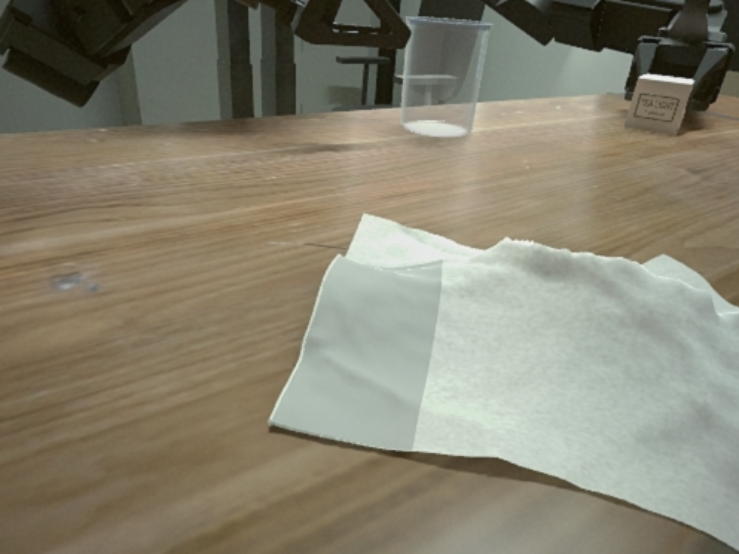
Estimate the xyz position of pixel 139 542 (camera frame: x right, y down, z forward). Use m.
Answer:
(-0.053, 0.061, 0.120)

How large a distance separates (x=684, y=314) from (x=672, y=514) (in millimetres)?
68

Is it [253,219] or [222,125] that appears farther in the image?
[222,125]

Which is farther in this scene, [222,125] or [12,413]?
[222,125]

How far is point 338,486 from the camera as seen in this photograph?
13.7 cm

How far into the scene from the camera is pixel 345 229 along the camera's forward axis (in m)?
0.282

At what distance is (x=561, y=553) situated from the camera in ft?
0.409

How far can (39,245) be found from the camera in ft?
0.795

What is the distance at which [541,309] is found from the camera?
0.625ft

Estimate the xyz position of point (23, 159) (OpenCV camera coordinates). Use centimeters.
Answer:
(-23.1, -7.8, 34.8)

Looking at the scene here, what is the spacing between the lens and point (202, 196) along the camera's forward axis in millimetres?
310

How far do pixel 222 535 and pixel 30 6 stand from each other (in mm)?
558

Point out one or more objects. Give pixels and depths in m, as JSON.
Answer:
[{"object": "white tissue", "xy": [381, 375], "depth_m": 0.173}, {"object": "small white box", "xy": [662, 104], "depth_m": 0.552}, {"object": "clear measuring cup", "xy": [448, 94], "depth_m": 0.451}]

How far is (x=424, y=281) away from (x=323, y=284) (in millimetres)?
40

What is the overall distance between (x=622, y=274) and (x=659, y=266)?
0.072 meters

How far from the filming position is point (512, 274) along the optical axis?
20.2cm

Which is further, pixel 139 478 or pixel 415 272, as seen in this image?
pixel 415 272

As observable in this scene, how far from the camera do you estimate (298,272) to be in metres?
0.237
